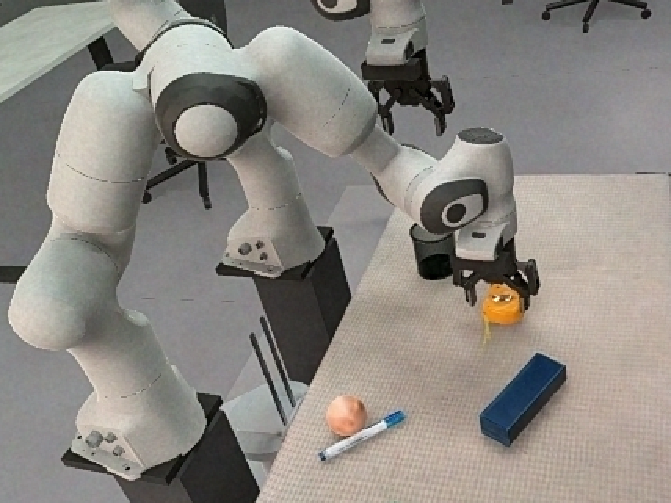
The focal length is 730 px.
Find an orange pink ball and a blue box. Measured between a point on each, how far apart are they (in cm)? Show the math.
Orange pink ball: pixel (350, 412), depth ≈ 110.4 cm
Blue box: pixel (546, 375), depth ≈ 111.5 cm
Gap in the image plane ≈ 30.2 cm
Depth gap = 111.5 − 110.4 = 1.1 cm
Straight-line distance = √(gap in the image plane² + depth gap²) = √(30.2² + 1.1²) = 30.2 cm
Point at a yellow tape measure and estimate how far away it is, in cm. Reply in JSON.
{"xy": [507, 300], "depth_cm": 127.1}
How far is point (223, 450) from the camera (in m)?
1.235
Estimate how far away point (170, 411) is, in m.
1.121
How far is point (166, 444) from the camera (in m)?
1.130
